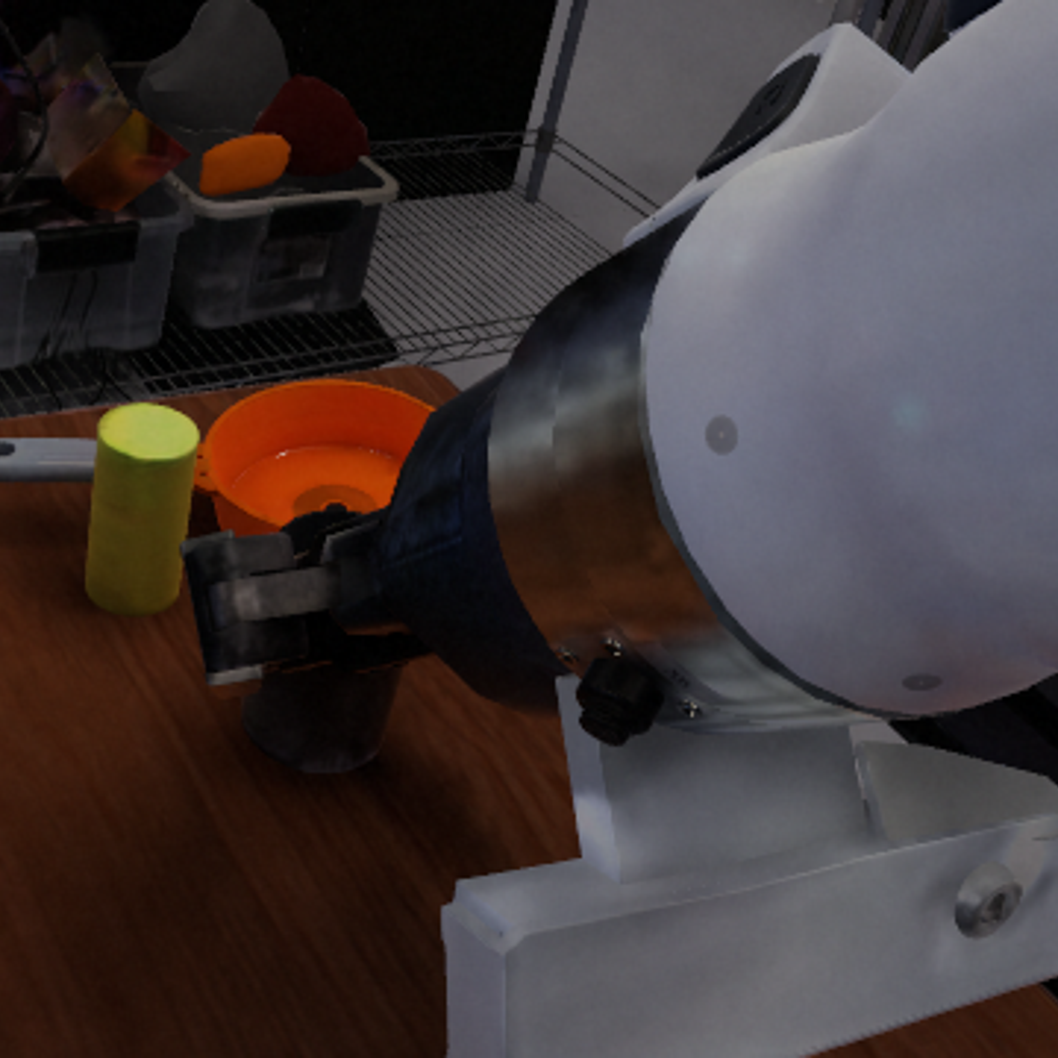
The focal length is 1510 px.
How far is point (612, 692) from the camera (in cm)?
23.3
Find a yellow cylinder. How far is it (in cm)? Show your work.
Location: (154, 468)
Edges: (131, 617), (150, 405)
Size in pixels = sqrt((150 - 131)^2 + (617 - 405)^2) = 213 px
Actual size ≈ 6.6 cm
Depth = focal length * actual size / size in pixels = 1510 * 6.6 / 213 = 46.8 cm
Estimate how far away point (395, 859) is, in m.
0.412
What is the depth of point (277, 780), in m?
0.427
